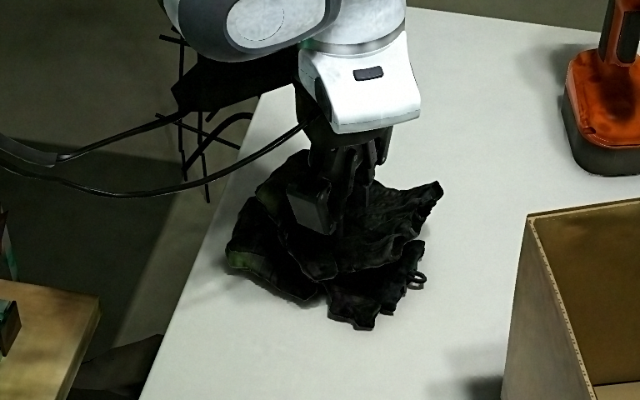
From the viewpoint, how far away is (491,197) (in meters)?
1.09

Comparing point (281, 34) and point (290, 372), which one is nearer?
point (281, 34)

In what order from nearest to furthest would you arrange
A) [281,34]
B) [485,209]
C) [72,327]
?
[281,34] < [485,209] < [72,327]

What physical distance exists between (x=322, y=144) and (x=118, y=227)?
4.682ft

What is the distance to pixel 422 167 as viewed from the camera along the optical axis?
44.23 inches

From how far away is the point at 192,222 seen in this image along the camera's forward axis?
89.74 inches

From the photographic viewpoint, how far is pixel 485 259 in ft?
3.41

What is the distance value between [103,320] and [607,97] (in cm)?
124.9

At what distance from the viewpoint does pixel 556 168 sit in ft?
3.68

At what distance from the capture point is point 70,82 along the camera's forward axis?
2578 millimetres

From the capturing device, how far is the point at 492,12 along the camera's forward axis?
2.75m

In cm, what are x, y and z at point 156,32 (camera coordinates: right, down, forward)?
(-37.5, -38.5, 270.6)

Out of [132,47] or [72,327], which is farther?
[132,47]

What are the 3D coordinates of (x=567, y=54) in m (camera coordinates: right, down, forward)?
(0.261, -0.153, 1.244)

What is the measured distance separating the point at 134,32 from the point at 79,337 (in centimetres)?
164.5

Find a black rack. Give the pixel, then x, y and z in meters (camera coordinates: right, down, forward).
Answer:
[244, 116], at (-0.110, -0.122, 1.714)

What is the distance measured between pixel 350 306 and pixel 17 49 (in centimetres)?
187.5

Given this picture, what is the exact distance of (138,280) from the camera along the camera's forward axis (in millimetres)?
2174
